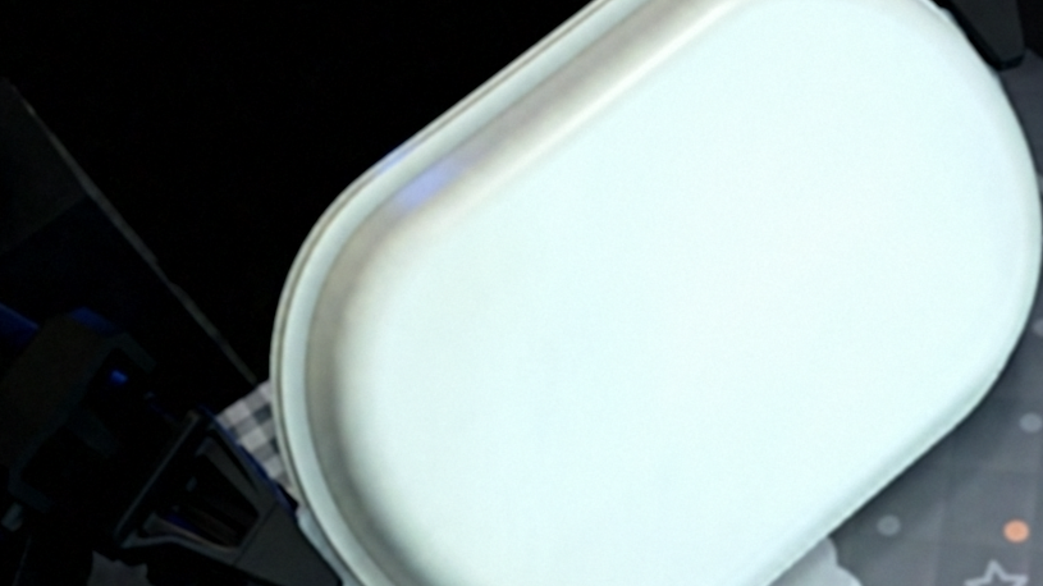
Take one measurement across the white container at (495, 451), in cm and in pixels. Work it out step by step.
Physical size ≈ 20.1 cm
Opposite edges: (483, 85), (824, 536)
Apparent size = √((824 − 483)² + (536 − 85)²) = 565 px
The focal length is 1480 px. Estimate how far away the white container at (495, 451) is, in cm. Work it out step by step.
Distance from the camera = focal length × physical size / apparent size = 1480 × 20.1 / 565 = 52.7 cm
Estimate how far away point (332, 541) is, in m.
0.520
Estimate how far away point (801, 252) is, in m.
0.514
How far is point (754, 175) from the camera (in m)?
0.508
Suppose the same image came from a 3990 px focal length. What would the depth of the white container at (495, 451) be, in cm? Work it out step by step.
Distance from the camera = focal length × physical size / apparent size = 3990 × 20.1 / 565 = 141.9 cm
